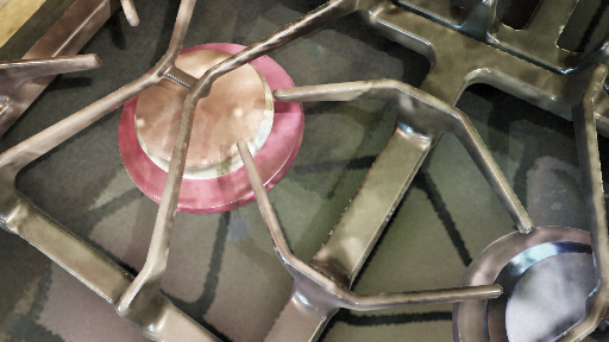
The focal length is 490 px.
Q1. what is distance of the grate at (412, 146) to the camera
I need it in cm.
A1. That's 25.8 cm.

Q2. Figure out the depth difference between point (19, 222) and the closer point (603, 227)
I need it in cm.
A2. Approximately 5.2 cm.

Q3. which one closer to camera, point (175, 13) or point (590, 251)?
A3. Point (590, 251), I think.

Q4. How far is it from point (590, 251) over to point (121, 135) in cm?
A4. approx 26.4 cm

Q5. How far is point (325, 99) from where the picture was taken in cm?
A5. Looks like 25.1 cm.

